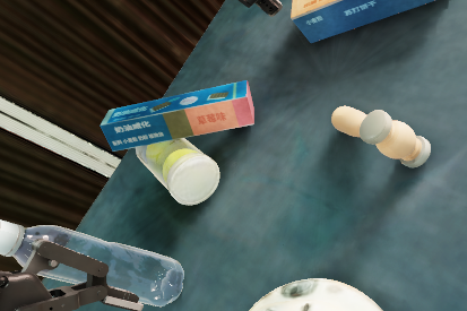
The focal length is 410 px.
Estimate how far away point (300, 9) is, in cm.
55.5
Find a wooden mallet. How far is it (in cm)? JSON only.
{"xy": [386, 134], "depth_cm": 38.1}
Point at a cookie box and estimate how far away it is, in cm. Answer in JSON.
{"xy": [144, 124], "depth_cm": 57.6}
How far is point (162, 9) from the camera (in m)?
1.031
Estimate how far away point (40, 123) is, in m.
0.885
